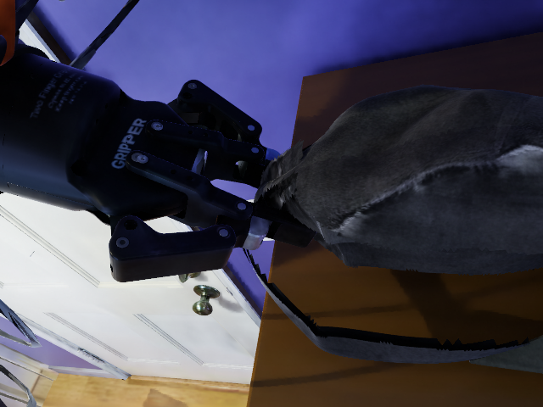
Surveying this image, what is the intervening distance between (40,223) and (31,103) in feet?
2.768

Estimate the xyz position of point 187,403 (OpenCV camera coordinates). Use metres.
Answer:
(-0.381, 0.901, 1.802)

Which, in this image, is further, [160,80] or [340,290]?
[160,80]

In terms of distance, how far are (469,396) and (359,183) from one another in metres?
0.147

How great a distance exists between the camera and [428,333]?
0.819 ft

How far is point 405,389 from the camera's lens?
234 millimetres

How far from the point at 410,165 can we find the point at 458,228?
0.031m

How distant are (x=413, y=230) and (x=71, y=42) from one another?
513 mm

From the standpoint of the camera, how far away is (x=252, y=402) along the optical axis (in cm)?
25.6

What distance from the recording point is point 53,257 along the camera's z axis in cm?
102.0

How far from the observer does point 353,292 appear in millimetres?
283

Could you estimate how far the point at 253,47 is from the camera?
47.4 cm

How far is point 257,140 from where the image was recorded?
0.821 feet

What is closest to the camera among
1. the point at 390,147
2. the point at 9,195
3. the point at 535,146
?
the point at 535,146

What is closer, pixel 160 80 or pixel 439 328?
pixel 439 328

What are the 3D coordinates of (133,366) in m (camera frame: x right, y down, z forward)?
(-0.630, 0.746, 1.824)

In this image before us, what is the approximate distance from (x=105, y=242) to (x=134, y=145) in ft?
2.603

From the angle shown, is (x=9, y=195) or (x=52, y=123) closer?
(x=52, y=123)

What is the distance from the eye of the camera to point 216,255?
0.200 m

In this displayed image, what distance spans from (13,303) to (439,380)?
151.2 cm

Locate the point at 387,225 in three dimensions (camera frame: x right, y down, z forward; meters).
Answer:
(0.047, 0.009, 0.161)

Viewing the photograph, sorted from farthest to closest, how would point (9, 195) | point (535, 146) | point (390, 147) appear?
1. point (9, 195)
2. point (390, 147)
3. point (535, 146)

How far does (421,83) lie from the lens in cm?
40.1
